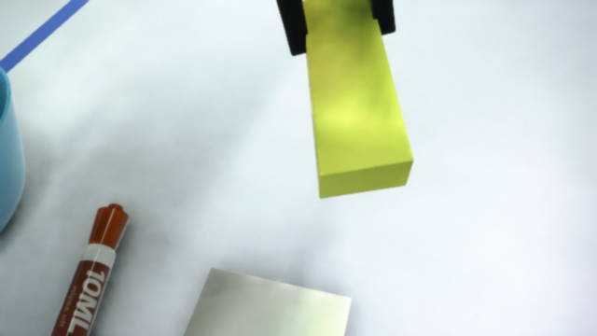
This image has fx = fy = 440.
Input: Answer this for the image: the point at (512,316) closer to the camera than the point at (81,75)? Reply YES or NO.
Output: YES
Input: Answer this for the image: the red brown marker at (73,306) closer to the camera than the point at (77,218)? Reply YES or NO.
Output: YES
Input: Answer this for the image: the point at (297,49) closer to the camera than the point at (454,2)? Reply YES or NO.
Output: YES
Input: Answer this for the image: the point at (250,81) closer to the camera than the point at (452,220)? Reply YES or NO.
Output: NO
